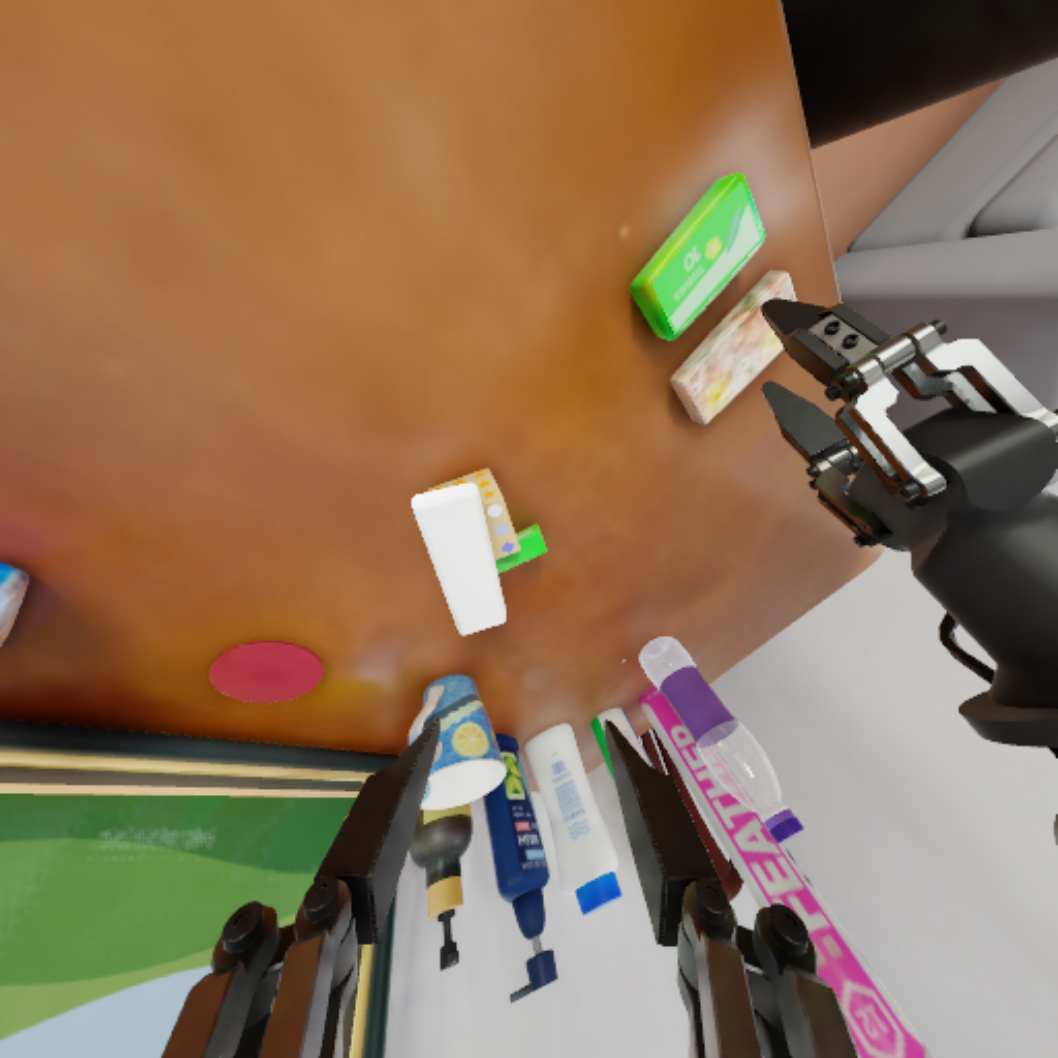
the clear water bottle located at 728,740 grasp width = 5.7 cm
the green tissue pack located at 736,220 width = 5.2 cm
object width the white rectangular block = 4.1 cm
